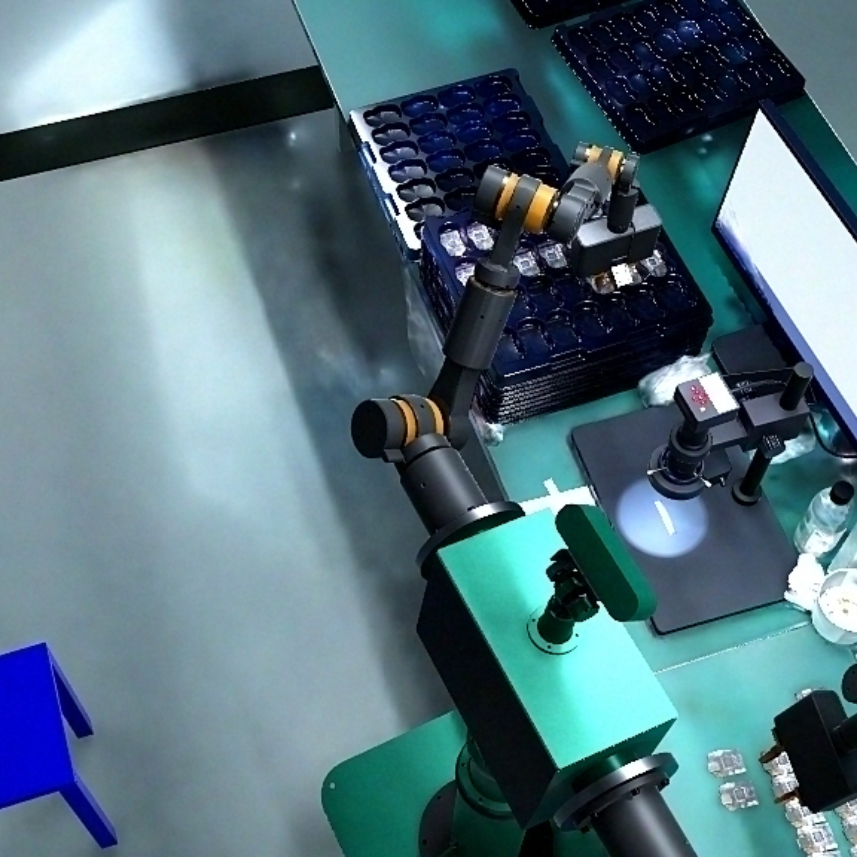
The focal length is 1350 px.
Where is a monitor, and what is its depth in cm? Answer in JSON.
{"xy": [802, 280], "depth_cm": 227.9}
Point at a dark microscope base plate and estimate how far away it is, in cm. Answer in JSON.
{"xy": [683, 506], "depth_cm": 228.3}
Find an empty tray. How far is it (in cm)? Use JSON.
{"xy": [720, 75], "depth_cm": 278.4}
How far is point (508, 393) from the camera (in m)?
2.292
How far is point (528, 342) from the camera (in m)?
2.309
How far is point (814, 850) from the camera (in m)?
1.998
